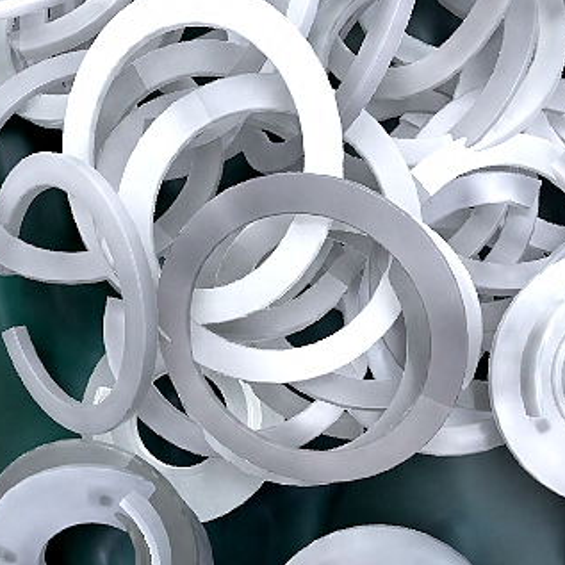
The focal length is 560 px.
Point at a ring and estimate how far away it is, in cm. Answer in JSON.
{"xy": [442, 359], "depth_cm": 8.5}
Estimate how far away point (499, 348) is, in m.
0.096
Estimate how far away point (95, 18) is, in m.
0.111
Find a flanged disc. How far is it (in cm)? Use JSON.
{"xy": [54, 489], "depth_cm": 10.6}
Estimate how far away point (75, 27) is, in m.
0.111
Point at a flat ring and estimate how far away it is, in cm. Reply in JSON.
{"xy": [157, 6], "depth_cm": 8.5}
